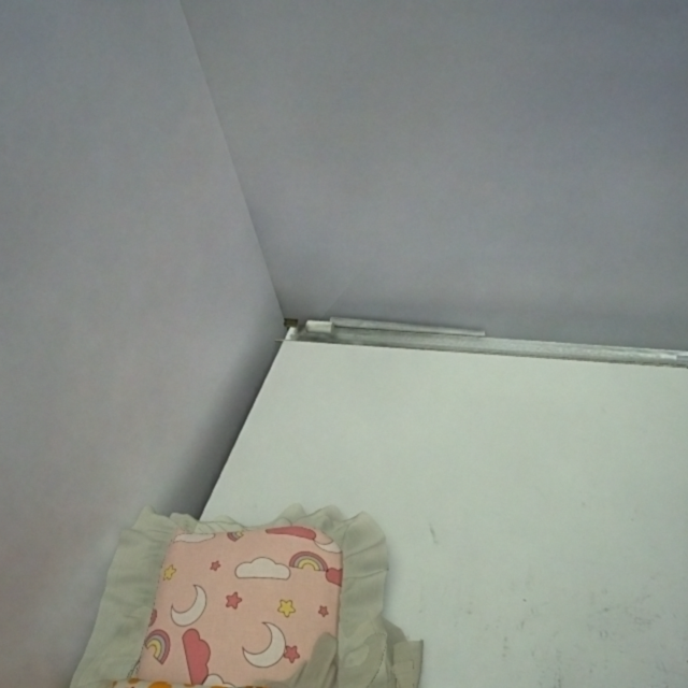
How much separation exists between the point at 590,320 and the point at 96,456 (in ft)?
1.444

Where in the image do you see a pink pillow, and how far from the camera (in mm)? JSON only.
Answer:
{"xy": [314, 575], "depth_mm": 483}

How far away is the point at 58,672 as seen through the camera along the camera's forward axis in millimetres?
459

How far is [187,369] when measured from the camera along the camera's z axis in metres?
0.580

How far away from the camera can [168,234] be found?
54.1 cm

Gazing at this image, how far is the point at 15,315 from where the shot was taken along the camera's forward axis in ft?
1.324

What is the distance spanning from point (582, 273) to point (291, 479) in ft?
1.009

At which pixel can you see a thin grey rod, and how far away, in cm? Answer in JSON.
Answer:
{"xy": [315, 327], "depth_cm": 72.5}

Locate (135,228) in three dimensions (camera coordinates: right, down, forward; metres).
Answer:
(-0.149, -0.083, 0.503)

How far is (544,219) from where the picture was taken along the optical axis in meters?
0.583

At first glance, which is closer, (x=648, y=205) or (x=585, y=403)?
(x=648, y=205)

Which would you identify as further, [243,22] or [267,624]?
[243,22]

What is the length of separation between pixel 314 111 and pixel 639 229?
0.918 feet

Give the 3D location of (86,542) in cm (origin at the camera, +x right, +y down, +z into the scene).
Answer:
(-17.5, 13.5, 47.6)

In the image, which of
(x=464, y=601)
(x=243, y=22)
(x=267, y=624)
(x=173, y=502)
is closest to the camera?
(x=267, y=624)

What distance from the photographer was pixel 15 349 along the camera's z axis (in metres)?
0.405

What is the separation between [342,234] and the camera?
2.148 ft

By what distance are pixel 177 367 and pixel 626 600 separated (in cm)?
37.0

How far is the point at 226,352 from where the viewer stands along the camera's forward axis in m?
0.640
